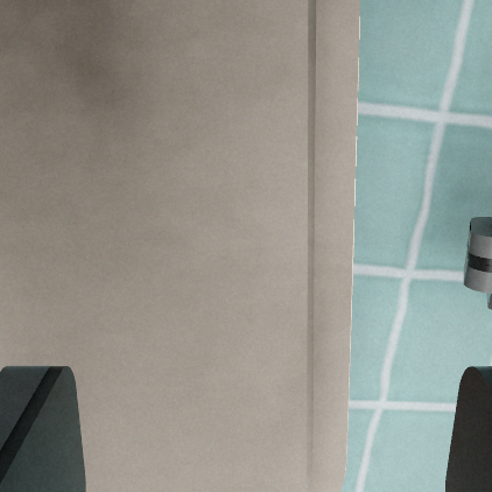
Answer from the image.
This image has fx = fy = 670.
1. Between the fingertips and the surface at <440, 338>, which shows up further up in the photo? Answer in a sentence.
The surface at <440, 338> is further up in the photo.
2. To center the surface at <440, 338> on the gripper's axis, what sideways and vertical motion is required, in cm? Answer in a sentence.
The gripper should go 6.5 cm to the right and 5.0 cm down.
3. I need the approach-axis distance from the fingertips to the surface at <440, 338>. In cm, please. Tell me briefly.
Estimated 14.0 cm.
